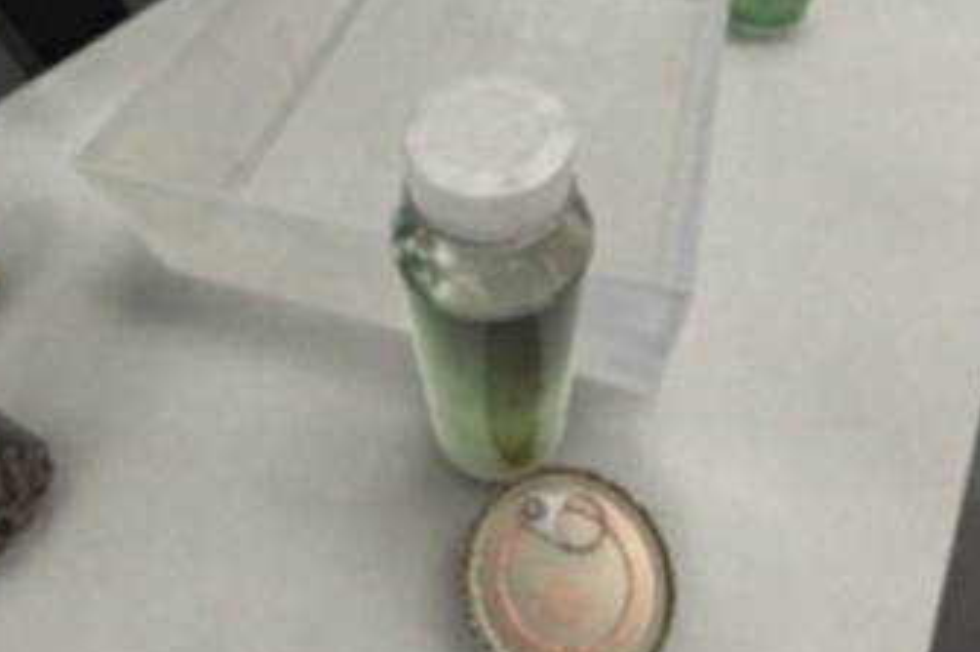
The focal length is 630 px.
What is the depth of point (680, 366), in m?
0.300
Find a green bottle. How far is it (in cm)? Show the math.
Location: (498, 369)
Opposite edges: (409, 329), (579, 323)
Size in the image = sqrt((579 - 409)^2 + (329 - 323)^2) = 170 px
Physical size ≈ 4.9 cm
Distance from the camera = focal length * physical size / size in the image = 630 * 4.9 / 170 = 18.2 cm
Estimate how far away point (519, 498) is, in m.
0.238
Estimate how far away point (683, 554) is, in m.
0.252
